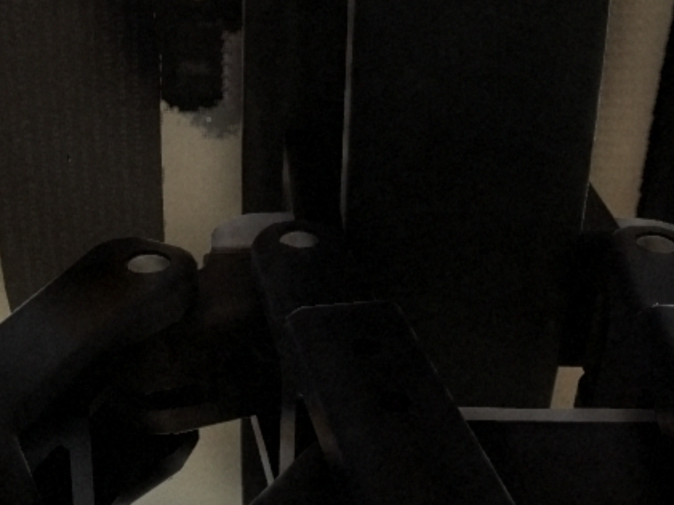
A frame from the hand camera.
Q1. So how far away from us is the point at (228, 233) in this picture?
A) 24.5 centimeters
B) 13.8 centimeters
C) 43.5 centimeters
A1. B

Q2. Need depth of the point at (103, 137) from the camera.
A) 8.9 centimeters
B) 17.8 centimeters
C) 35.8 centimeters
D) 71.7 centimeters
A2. B

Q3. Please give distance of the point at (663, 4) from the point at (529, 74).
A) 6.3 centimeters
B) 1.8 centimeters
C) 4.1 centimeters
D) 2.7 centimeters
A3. A

